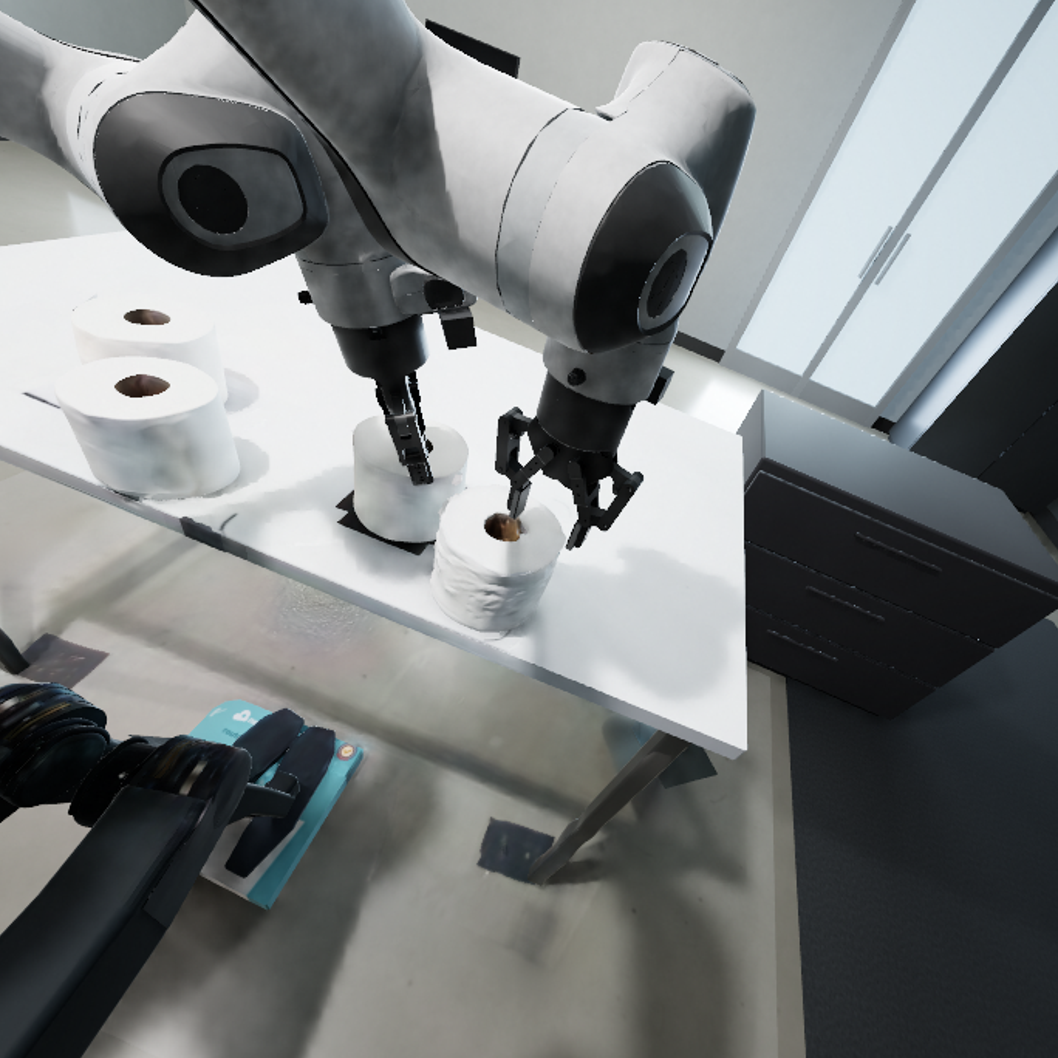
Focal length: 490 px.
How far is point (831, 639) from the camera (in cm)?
147.2
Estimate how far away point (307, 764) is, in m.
1.00
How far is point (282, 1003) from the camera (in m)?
0.81
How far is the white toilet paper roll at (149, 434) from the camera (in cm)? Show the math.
Physical size ≈ 15.4 cm
Edges: (126, 357), (169, 499)
Size in the image = √((169 − 126)² + (499 − 357)²) = 148 px
Depth = focal length × physical size / size in the image = 490 × 15.4 / 148 = 51.0 cm
